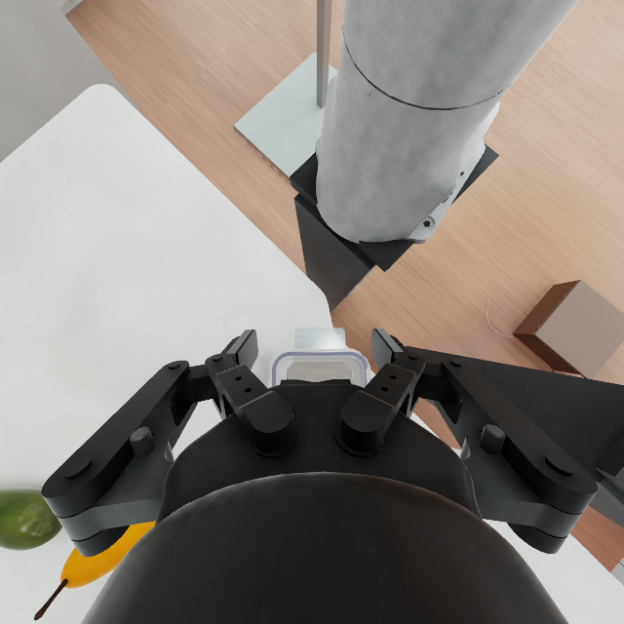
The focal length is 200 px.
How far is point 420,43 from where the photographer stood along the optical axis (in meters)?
0.088

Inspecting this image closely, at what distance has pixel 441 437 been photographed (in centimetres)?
89.3

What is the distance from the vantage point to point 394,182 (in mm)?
162

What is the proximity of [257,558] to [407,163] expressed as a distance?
197mm

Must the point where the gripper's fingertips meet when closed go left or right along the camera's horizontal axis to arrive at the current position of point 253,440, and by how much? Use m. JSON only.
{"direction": "left", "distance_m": 0.018}

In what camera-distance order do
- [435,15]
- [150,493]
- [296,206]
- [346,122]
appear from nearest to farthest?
[150,493] < [435,15] < [346,122] < [296,206]

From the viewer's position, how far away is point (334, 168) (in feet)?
0.609

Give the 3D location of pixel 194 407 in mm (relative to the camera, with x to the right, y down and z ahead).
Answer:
(-60, 49, 102)

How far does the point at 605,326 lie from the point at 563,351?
0.699ft

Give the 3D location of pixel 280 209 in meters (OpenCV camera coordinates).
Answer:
(-0.160, -0.518, 1.000)

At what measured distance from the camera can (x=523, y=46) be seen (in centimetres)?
8.8

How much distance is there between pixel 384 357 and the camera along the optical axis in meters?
0.121

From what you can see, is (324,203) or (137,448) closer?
(137,448)

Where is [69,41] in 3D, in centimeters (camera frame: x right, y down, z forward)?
(-96.5, -107.8, 79.1)

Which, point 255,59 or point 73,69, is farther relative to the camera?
point 255,59

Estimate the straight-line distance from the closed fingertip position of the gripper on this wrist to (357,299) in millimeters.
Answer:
832

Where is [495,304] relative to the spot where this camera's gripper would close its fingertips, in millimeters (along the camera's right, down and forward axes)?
(869, -54, 786)

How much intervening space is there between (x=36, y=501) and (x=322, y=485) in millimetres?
392

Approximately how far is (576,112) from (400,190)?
1790mm

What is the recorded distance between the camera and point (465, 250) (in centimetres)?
96.6

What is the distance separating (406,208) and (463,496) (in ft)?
0.684

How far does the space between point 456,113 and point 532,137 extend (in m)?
1.578

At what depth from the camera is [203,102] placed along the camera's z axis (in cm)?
106.0

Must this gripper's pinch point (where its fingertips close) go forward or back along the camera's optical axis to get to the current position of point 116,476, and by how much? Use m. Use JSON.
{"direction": "back", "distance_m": 0.099}

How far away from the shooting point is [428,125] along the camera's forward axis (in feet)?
0.387

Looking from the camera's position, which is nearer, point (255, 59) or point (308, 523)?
point (308, 523)

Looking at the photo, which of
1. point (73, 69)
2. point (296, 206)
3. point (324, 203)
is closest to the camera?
point (324, 203)
